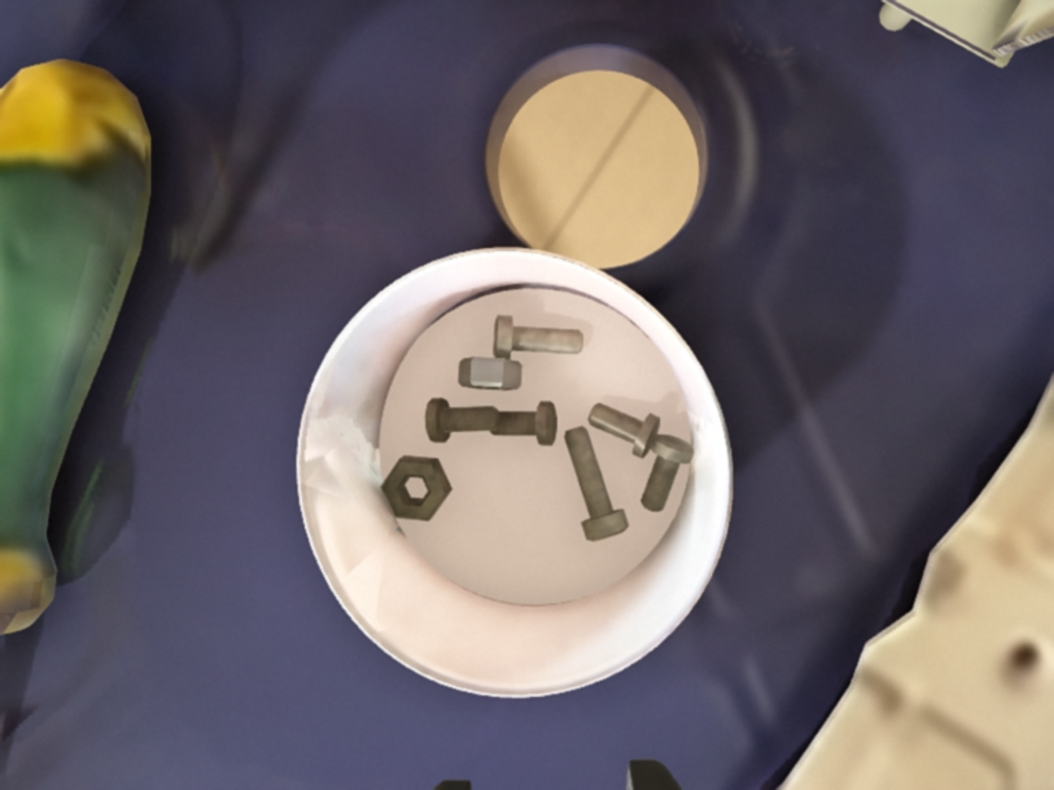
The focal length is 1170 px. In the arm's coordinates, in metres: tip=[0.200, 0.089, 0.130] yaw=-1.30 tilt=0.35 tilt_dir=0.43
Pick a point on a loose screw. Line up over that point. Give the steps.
Loose screw: at (659, 486)
Where the gripper would land: (585, 578)
Gap right in the picture ≈ 0.013 m
Gap up in the picture ≈ 0.017 m
Picture right, in the arm's axes = (cos(yaw), sin(yaw)) = (cos(-1.30), sin(-1.30)) = (0.267, -0.964)
Picture up, in the arm's axes = (-sin(yaw), cos(yaw)) = (0.964, 0.267)
Move = gap right × picture right + gap up × picture up = 0.013 × (0.267, -0.964) + 0.017 × (0.964, 0.267) = (0.020, -0.008) m
Goal = tip + move = (0.200, 0.089) + (0.020, -0.008) = (0.220, 0.081) m
Distance to move = √(0.020² + (-0.008)²) = 0.022 m
Lined up before moving (within 0.02 m)? 0.022 ≥ 0.02, so no
